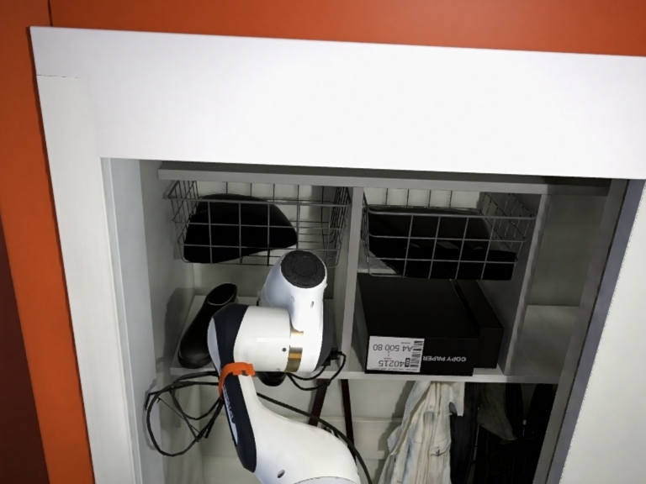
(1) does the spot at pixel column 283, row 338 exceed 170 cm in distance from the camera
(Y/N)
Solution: N
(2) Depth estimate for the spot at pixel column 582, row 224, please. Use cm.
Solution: 139.9 cm
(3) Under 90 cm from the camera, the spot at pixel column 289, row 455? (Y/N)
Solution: Y
